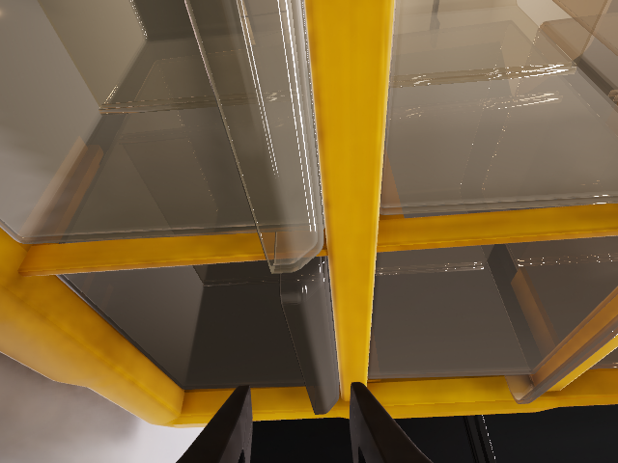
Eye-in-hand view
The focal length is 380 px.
Operator: Range to the surface at column 305, row 460 in centimeters? Reply in plain English.
Robot: Looking through the camera, the surface at column 305, row 460 is about 112 cm away.
Operator: Which of these two is further from the camera: the surface at column 463, row 233, the surface at column 284, row 458? Reply in plain English.
Robot: Between the surface at column 463, row 233 and the surface at column 284, row 458, the object deeper in the scene is the surface at column 284, row 458.
Operator: Tell me the distance from the viewpoint to the surface at column 261, row 422. In centimeters, please. Reply in plain English.
Robot: Seen from the camera, the surface at column 261, row 422 lies at a depth of 118 cm.
